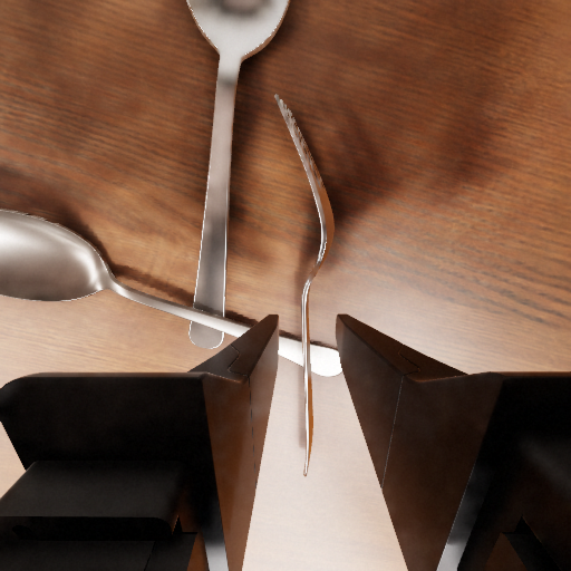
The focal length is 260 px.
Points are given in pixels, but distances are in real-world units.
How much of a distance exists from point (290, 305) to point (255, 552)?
21.1 cm

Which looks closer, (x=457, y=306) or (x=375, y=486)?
(x=457, y=306)

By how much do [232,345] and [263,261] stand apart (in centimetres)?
5.9

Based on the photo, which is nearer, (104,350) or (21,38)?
(21,38)

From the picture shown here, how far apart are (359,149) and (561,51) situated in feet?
0.266

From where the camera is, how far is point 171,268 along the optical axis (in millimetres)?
125

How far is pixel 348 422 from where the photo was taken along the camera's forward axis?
15.7 centimetres

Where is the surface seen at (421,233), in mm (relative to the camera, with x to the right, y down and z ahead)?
(64, -24, 120)

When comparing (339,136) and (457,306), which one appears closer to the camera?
(339,136)

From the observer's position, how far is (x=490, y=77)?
10.0 cm

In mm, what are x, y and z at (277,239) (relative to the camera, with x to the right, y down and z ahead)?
(-4, -22, 121)

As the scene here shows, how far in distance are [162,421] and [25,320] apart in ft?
0.513

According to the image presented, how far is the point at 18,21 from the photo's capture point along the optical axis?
95mm

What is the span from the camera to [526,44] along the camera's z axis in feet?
0.317

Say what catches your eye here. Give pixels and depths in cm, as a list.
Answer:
- silver spoon (37, 241): 11.4 cm

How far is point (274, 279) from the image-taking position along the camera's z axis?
0.127 meters

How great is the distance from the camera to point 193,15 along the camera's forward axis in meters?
0.090

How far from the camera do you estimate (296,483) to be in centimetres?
17.4
